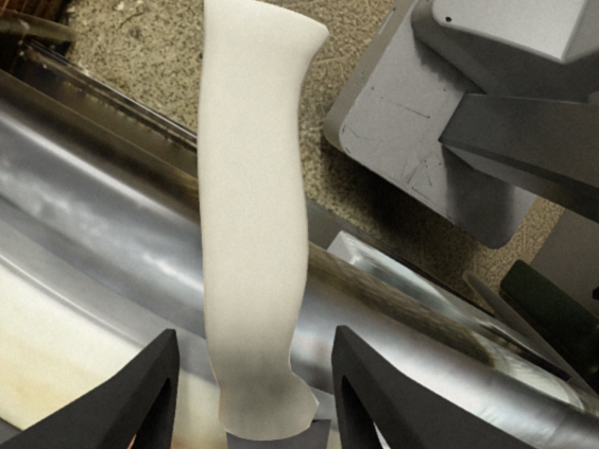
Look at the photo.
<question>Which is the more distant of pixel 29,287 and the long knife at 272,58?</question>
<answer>pixel 29,287</answer>
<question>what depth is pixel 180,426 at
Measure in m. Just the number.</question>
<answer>0.128</answer>
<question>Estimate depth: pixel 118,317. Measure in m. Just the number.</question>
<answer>0.116</answer>
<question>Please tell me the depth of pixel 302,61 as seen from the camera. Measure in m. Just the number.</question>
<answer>0.080</answer>
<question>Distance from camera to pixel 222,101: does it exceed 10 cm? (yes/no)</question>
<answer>No</answer>
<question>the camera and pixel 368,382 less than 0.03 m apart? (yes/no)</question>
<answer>No</answer>
